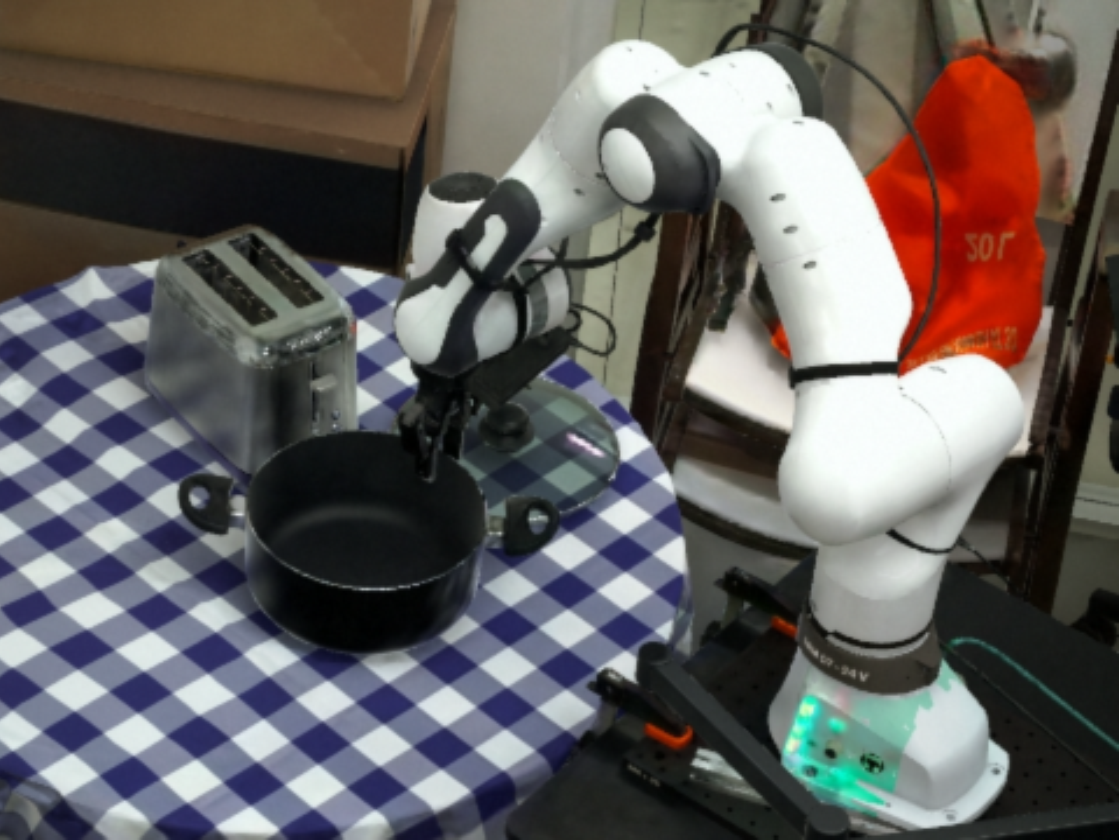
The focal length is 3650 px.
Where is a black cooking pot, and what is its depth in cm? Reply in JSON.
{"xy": [332, 584], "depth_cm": 357.5}
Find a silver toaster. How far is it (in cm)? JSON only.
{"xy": [259, 369], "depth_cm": 374.1}
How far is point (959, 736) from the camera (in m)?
3.272
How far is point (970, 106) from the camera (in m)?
4.356
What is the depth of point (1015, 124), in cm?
435.7
